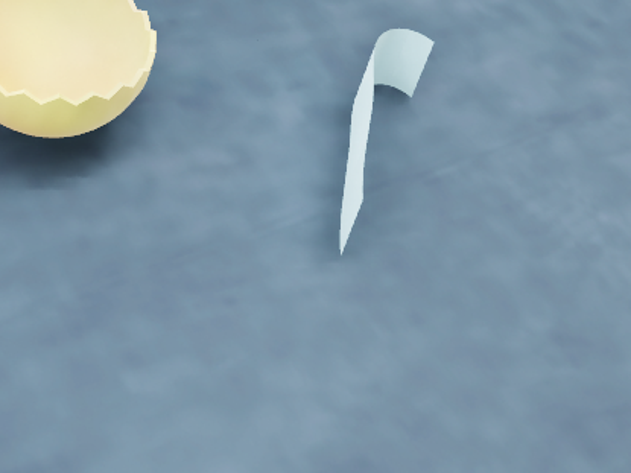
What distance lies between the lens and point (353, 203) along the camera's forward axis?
257 mm

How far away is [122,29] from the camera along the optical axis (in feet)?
0.884

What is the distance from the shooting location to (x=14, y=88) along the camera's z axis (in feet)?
0.876

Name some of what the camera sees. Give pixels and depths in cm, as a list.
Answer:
- long pale strip [400,72]: 30.3 cm
- yellow scalloped small cup [44,81]: 27.2 cm

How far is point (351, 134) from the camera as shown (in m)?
0.287

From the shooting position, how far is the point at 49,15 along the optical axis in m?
0.272

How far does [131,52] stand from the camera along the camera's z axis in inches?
10.53

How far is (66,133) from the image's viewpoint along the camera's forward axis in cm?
24.9

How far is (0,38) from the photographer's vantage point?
0.877ft
